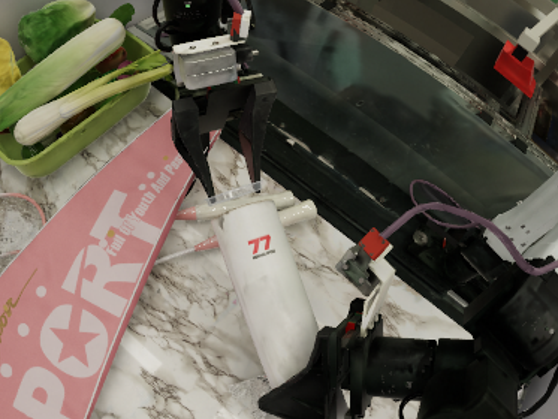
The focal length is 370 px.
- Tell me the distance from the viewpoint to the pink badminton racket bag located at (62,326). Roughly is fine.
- 44 cm
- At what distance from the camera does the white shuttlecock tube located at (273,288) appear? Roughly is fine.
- 33 cm
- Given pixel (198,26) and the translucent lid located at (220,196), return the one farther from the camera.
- The translucent lid located at (220,196)
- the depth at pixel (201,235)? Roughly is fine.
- 59 cm
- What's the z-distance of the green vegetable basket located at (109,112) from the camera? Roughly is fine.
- 61 cm
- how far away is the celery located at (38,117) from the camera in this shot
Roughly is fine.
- 51 cm
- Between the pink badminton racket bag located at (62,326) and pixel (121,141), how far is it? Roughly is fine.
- 35 cm
